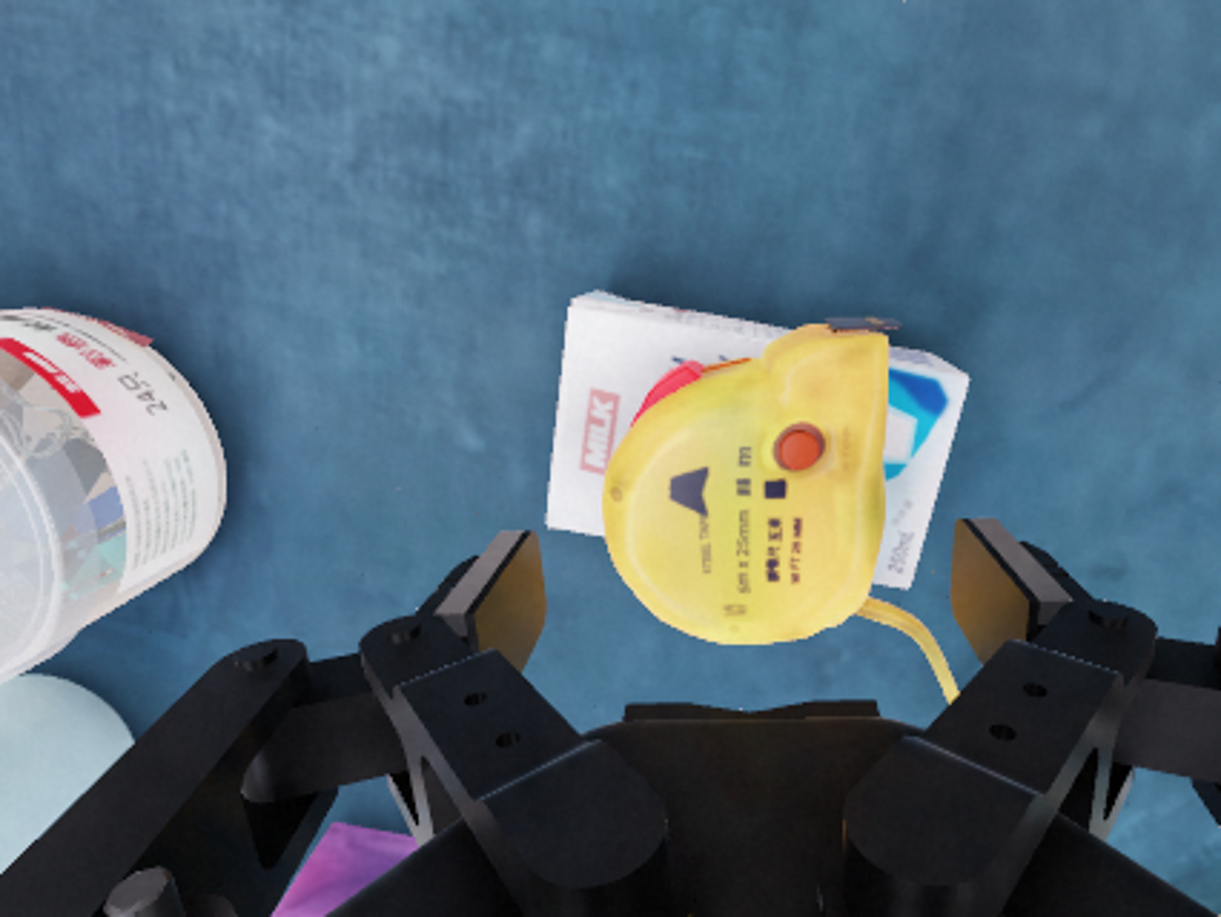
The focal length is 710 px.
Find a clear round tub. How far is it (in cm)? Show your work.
Position in the image: (73, 373)
Edges: (59, 310), (169, 575)
Size in pixels = √((169 - 59)² + (575 - 310)²) = 287 px
Real size ≈ 8.9 cm
Depth = focal length × real size / size in pixels = 710 × 8.9 / 287 = 22.0 cm
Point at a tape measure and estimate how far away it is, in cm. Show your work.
Position in the image: (792, 459)
Edges: (610, 553), (884, 510)
Size in pixels = √((884 - 610)² + (553 - 510)²) = 277 px
Real size ≈ 6.4 cm
Depth = focal length × real size / size in pixels = 710 × 6.4 / 277 = 16.4 cm
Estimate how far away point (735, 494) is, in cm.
15.9
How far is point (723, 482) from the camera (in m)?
0.159
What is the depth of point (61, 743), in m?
0.255
